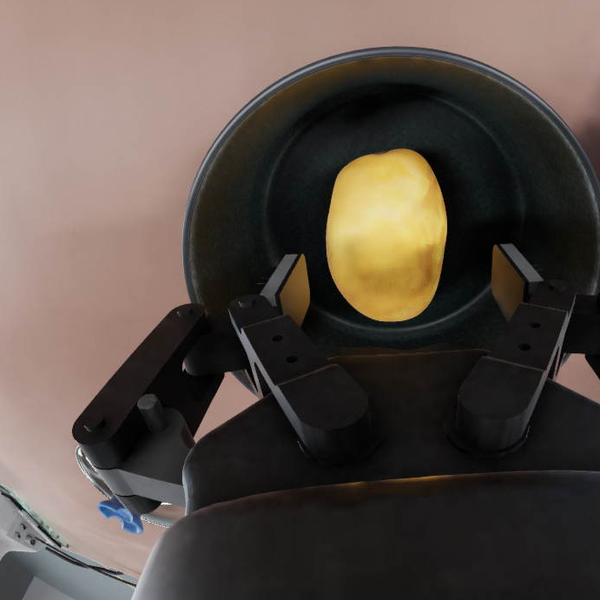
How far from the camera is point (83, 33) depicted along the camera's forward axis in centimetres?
19.5

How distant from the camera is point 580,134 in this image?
16.2cm

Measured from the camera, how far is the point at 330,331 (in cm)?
24.1

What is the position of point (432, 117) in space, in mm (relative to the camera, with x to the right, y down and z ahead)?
(68, -95, 176)

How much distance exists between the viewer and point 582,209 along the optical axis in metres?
0.12

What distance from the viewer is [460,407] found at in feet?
0.18

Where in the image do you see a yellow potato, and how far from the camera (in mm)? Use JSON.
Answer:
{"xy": [381, 204], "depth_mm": 163}

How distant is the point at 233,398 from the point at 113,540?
1.964 ft

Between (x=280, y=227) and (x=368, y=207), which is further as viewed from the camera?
(x=280, y=227)

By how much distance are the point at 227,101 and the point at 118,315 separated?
19.1cm

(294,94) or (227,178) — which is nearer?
(294,94)

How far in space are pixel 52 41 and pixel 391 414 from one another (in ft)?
1.04

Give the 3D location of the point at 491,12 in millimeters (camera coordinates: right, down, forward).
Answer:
(97, -151, 143)

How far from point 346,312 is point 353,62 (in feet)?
0.53

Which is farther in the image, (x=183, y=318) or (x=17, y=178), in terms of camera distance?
(x=17, y=178)

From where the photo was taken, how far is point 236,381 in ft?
0.98

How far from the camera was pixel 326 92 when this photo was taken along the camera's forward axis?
0.16 m

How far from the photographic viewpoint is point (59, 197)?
0.26 m
